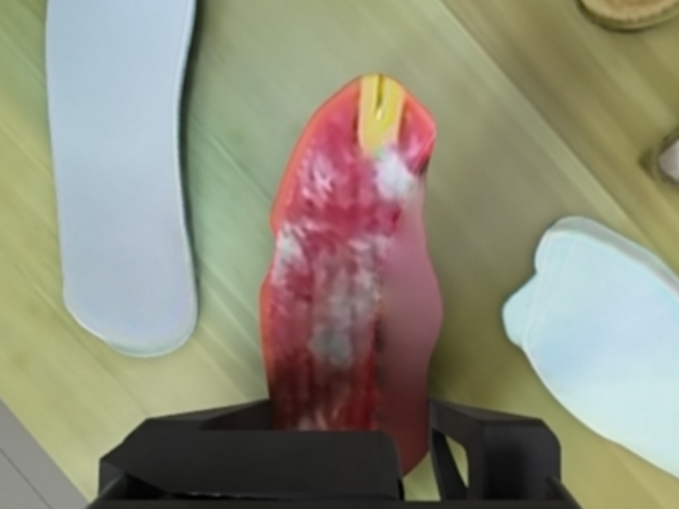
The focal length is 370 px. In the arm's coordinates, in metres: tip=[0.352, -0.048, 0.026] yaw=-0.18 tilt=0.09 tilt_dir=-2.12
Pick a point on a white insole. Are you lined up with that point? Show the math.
White insole: at (670, 394)
Where the gripper would land: (354, 389)
Error right in the picture ≈ 0.153 m
Error up in the picture ≈ 0.001 m
Picture right, in the arm's axes = (cos(yaw), sin(yaw)) = (cos(-0.18), sin(-0.18)) = (0.984, -0.179)
Picture up, in the arm's axes = (-sin(yaw), cos(yaw)) = (0.179, 0.984)
Move = error right * picture right + error up * picture up = 0.153 * (0.984, -0.179) + 0.001 * (0.179, 0.984) = (0.151, -0.026) m
Target = tip + move = (0.352, -0.048) + (0.151, -0.026) = (0.503, -0.074) m
Distance to move = sqrt(0.151^2 + (-0.026)^2) = 0.153 m
Lined up (within 0.02 m)? 0.153 >= 0.02, so no
